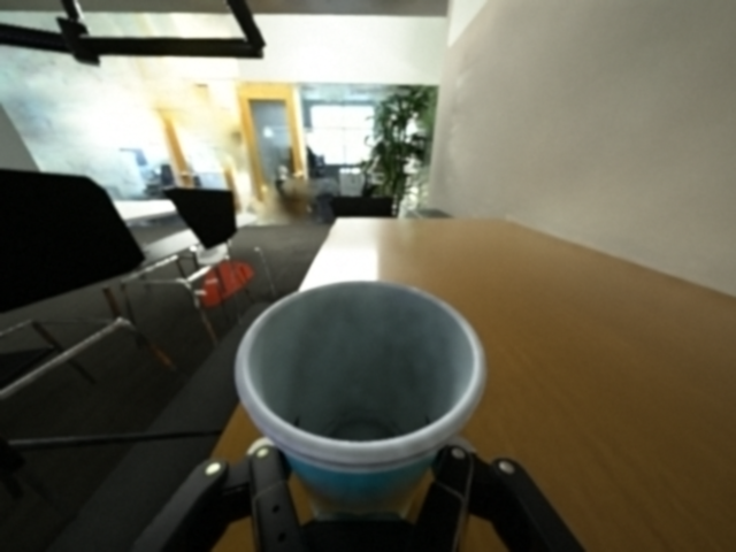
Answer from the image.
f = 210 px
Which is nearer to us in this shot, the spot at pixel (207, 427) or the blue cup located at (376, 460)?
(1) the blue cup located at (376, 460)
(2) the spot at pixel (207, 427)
(1)
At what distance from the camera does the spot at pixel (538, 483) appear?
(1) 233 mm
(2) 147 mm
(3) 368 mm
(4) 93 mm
(2)
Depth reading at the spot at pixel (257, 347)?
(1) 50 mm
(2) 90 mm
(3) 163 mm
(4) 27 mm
(2)
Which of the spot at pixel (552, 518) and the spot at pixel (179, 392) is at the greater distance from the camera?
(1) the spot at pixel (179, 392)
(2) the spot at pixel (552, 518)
(1)
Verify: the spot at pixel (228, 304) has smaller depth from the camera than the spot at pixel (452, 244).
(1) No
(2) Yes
(1)
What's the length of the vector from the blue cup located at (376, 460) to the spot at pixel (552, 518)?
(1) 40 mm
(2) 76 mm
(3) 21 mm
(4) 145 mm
(2)
